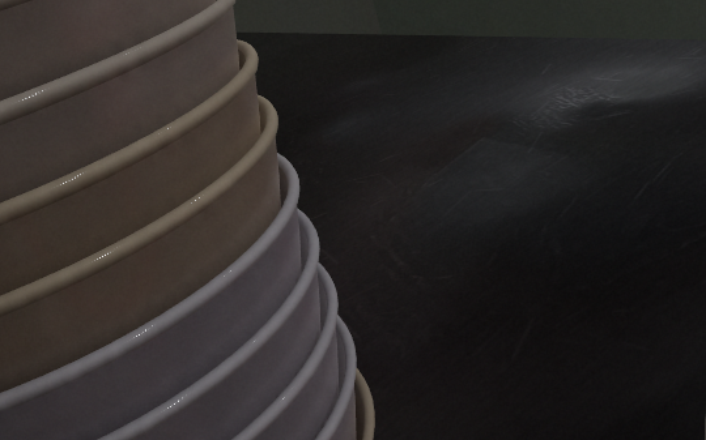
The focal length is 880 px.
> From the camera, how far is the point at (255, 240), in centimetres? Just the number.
13.1
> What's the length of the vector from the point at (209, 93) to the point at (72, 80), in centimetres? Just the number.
2.4
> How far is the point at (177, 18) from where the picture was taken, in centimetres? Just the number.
11.8
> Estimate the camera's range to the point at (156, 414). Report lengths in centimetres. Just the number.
11.5
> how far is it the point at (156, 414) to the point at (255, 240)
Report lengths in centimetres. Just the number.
2.9
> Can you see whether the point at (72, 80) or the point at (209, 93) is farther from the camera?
point at (209, 93)
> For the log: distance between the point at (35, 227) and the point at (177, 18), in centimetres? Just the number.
3.4
